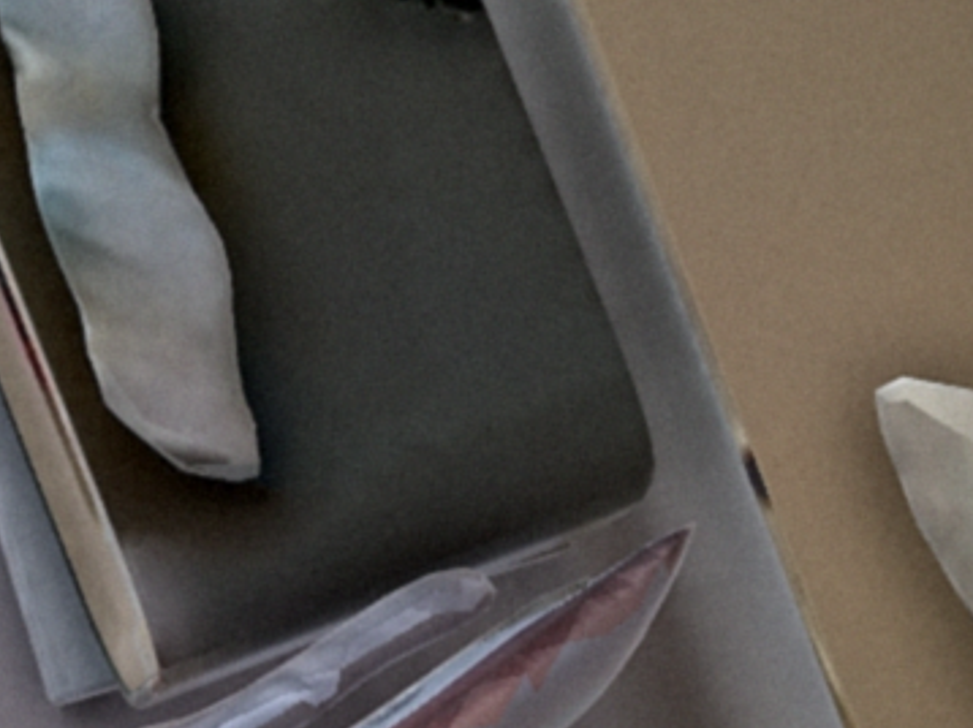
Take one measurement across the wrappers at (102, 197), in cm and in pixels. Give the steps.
Actual size: about 3.3 cm
Edge pixels: (41, 216), (184, 174)
Size in pixels = sqrt((184 - 41)^2 + (216 - 174)^2) = 149 px
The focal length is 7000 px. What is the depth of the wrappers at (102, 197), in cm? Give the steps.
Depth = focal length * actual size / size in pixels = 7000 * 3.3 / 149 = 155.0 cm
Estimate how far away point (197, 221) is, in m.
1.496
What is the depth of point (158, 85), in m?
1.524
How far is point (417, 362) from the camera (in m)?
1.522
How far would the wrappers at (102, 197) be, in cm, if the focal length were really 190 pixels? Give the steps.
Depth = focal length * actual size / size in pixels = 190 * 3.3 / 149 = 4.2 cm
